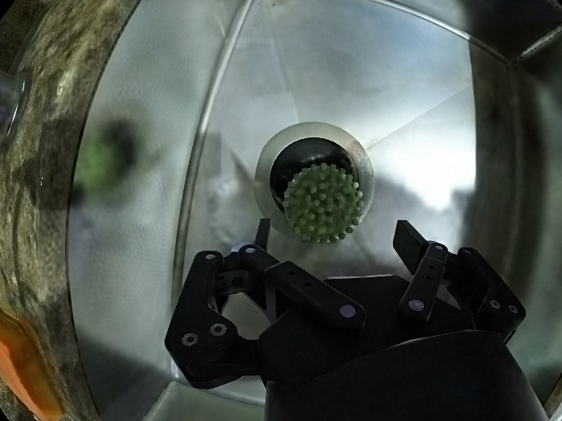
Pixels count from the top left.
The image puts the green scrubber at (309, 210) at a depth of 18.8 centimetres.
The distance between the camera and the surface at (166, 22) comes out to 11.3 centimetres.
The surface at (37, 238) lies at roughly 6.6 centimetres from the camera.
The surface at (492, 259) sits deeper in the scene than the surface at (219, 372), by 13.6 centimetres.
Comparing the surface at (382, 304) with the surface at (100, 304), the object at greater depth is the surface at (100, 304).
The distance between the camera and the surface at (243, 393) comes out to 22.0 centimetres.
